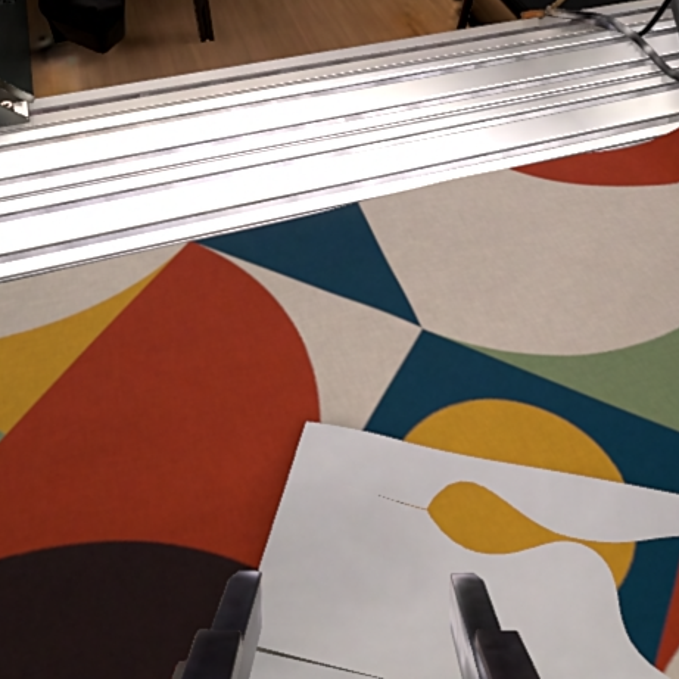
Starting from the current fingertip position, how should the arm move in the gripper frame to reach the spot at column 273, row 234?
5.8 centimetres left, 10.5 centimetres up and 28.0 centimetres forward.

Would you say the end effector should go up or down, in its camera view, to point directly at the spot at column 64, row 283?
Up.

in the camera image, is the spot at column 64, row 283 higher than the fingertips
Yes.

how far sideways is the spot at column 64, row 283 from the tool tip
18.4 centimetres left.

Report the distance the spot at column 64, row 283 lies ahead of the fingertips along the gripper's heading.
Approximately 24.5 centimetres.

